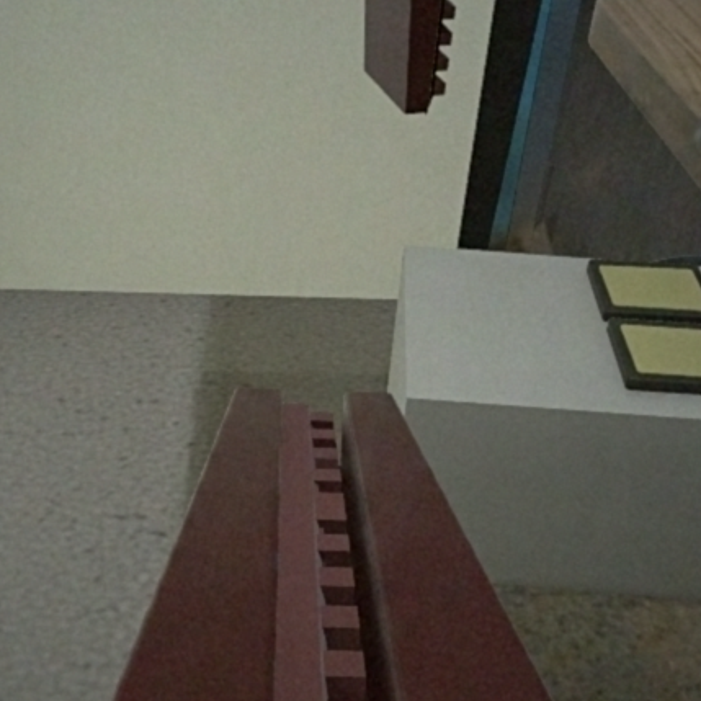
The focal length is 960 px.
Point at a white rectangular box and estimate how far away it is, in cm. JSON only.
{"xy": [625, 392], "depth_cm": 119.3}
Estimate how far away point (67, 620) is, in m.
1.287
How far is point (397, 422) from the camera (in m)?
0.070
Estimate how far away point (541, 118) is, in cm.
184.1
